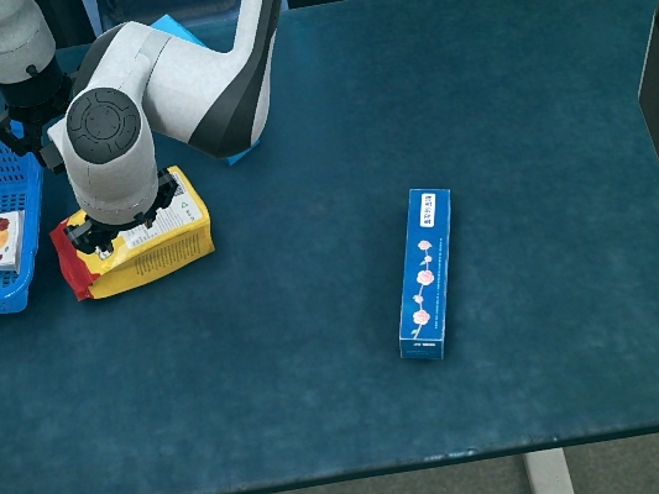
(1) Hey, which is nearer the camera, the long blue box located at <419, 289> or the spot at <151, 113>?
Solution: The spot at <151, 113>.
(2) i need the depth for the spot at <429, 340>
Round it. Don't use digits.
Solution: Five feet.
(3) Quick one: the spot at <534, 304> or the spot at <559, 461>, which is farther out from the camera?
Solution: The spot at <559, 461>.
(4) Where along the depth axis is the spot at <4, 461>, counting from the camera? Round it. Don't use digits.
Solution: Five feet.
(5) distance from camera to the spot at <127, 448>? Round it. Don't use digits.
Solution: Five feet.
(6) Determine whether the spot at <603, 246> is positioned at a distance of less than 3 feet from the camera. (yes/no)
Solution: No.
